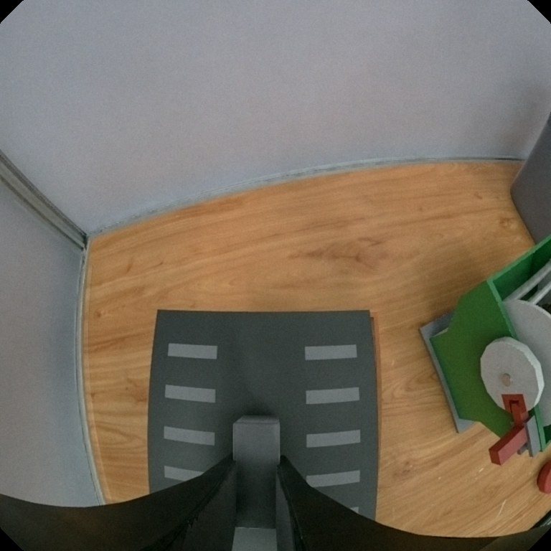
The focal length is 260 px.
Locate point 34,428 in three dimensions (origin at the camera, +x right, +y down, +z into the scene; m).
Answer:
(-0.339, 0.216, 0.200)

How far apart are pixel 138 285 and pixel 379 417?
0.35m

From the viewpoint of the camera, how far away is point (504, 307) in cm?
14.4

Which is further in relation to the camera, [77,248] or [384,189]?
[77,248]

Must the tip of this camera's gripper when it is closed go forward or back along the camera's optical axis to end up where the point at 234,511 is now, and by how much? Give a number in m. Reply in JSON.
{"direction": "back", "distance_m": 0.020}

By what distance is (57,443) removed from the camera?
0.23 meters

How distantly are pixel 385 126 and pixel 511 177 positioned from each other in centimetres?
34.4

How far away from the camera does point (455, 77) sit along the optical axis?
243 mm

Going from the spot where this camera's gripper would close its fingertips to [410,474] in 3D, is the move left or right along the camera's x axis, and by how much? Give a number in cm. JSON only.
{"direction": "right", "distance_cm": 16.7}

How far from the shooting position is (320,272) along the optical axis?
12.79 inches

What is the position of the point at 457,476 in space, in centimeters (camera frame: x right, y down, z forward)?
(23.2, 25.6, 19.7)

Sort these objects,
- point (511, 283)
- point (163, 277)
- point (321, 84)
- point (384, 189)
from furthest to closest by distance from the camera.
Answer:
point (384, 189), point (163, 277), point (321, 84), point (511, 283)

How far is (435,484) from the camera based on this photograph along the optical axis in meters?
0.20

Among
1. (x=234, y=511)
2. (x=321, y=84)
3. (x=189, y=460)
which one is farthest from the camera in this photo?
(x=321, y=84)

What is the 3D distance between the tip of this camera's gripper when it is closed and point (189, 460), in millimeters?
36

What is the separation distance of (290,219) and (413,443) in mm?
339

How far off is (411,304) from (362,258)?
0.09 m

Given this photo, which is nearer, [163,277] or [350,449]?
[350,449]

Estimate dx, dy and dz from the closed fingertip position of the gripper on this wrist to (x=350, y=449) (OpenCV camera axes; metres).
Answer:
(0.039, 0.008, 0.011)

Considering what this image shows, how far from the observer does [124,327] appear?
319mm

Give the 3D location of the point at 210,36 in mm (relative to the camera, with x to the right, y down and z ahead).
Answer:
(-69, -254, 184)

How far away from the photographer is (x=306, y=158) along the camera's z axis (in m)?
0.39

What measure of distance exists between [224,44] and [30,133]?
281 mm

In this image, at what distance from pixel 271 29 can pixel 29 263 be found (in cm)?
46.9

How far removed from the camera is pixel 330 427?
0.317 feet

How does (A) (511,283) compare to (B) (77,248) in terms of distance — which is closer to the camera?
(A) (511,283)

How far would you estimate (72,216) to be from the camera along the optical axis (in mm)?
359
